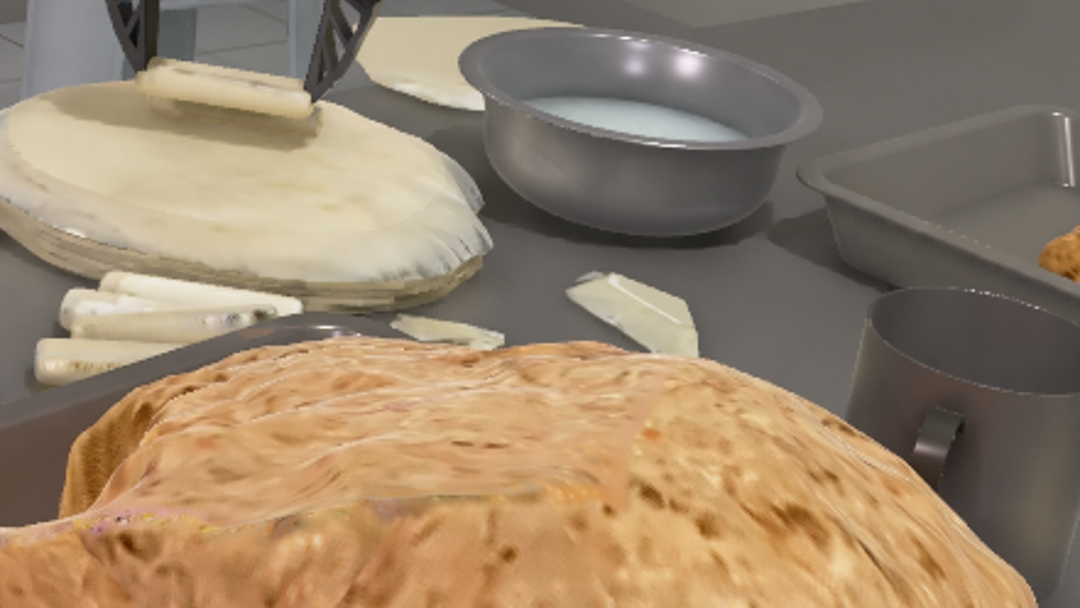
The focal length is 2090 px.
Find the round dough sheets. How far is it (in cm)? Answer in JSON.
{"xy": [84, 128], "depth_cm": 95.7}
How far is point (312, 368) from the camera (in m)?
0.56
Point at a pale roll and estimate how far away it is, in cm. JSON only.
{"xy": [204, 77], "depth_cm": 94.9}
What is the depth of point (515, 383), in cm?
52.9
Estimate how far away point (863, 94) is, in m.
1.36
